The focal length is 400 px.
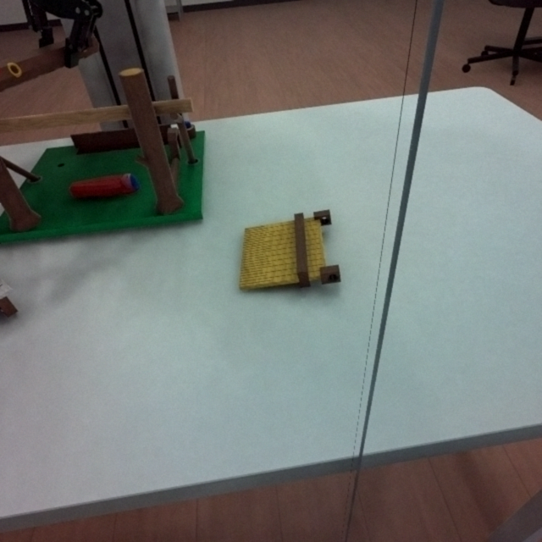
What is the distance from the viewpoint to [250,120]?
2.244ft

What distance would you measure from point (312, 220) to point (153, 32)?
638 millimetres

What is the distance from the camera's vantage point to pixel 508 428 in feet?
0.894

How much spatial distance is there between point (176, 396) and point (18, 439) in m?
0.116

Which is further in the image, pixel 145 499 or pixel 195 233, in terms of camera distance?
pixel 195 233

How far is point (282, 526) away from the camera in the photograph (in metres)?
0.882

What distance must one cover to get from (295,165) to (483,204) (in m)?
0.243

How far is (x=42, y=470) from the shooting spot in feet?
0.899

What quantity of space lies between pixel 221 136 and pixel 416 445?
21.06 inches

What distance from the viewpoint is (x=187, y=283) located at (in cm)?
40.0

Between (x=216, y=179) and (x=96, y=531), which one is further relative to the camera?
(x=96, y=531)

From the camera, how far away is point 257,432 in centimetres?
28.3

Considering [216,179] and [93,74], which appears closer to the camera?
[216,179]

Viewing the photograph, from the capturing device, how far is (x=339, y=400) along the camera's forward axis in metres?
0.297

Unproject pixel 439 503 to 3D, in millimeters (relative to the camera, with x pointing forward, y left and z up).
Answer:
(893, -380, -522)

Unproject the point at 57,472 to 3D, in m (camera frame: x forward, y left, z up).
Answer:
(0.272, 0.146, -0.138)

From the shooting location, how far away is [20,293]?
406 millimetres
